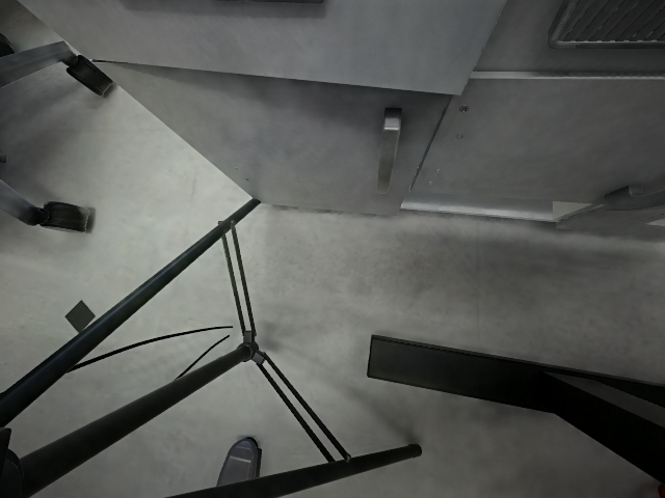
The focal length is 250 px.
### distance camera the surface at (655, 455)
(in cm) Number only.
23.7

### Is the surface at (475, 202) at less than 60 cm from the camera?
yes

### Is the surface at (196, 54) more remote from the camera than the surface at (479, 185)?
no

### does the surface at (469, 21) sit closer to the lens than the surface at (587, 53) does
yes

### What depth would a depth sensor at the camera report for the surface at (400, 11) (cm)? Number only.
10.7

